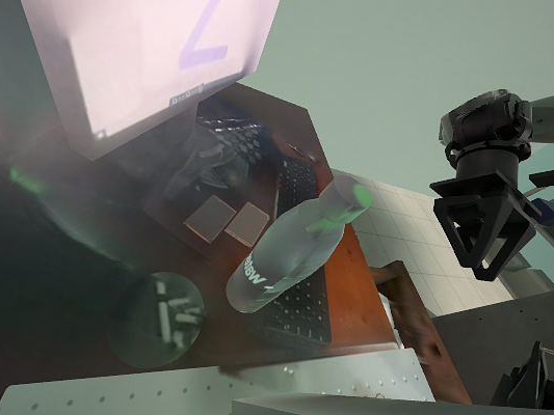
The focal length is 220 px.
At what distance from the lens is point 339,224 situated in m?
0.174

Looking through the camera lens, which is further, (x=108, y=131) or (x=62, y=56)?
(x=108, y=131)

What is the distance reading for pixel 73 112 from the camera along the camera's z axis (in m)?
0.177

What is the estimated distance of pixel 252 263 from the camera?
0.784 feet

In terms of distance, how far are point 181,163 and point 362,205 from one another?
0.378 metres

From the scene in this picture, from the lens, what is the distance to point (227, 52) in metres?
0.361

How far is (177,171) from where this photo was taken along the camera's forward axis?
0.417 metres

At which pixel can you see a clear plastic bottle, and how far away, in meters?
(275, 266), 0.204 meters

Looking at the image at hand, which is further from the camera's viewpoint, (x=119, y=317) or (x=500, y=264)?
(x=500, y=264)

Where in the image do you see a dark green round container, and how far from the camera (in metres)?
(166, 299), 0.261 metres

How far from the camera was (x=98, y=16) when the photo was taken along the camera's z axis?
15.0cm

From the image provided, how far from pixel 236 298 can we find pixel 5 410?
0.703 feet

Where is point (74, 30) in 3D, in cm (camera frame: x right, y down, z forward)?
(-14.1, -12.3, 14.1)

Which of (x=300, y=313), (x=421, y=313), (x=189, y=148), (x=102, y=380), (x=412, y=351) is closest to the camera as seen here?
(x=102, y=380)

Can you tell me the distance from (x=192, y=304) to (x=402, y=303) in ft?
1.627

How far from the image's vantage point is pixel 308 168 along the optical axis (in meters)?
0.594

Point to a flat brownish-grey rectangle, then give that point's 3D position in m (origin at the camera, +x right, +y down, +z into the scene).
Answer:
(249, 216), at (-0.056, 0.018, 0.429)

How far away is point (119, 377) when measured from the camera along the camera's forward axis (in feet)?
0.666

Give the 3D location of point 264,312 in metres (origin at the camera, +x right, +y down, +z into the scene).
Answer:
(-0.021, 0.161, 0.329)

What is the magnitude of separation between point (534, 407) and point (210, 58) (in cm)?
57.9
